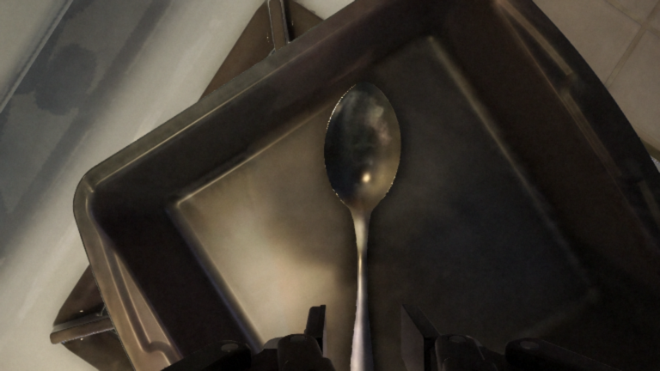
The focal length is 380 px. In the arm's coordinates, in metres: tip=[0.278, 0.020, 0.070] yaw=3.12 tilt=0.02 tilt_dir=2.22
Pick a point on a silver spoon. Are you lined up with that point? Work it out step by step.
Silver spoon: pixel (372, 151)
Where the gripper would land: (353, 292)
Offset right in the picture: about 0.010 m
Offset up in the picture: about 0.078 m
Picture right, in the arm's axes = (cos(yaw), sin(yaw)) = (cos(3.12), sin(3.12)) = (-1.000, 0.022)
Picture up, in the arm's axes = (-sin(yaw), cos(yaw)) = (-0.022, -1.000)
Move = offset right * picture right + offset up * picture up = 0.010 * (-1.000, 0.022) + 0.078 * (-0.022, -1.000) = (-0.012, -0.078) m
Goal = tip + move = (0.278, 0.020) + (-0.012, -0.078) = (0.266, -0.058) m
Distance to move = sqrt((-0.012)^2 + (-0.078)^2) = 0.079 m
Lined up (within 0.02 m)? 0.079 >= 0.02, so no
